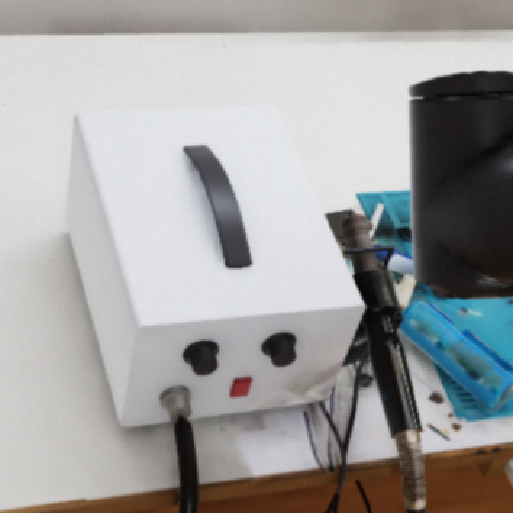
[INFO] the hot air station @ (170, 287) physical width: 22.8 cm
